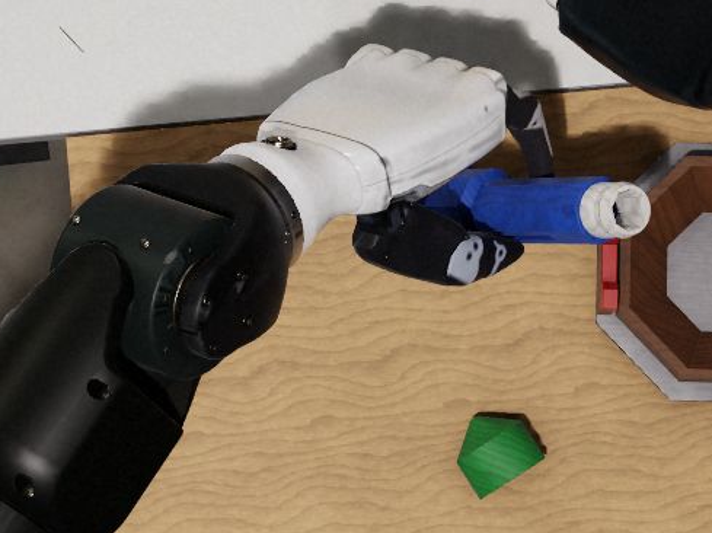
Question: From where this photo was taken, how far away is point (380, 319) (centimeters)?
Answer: Around 160 cm.

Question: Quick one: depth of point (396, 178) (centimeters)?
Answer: Its depth is about 138 cm.

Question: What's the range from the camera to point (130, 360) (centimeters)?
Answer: I'd estimate 131 cm.

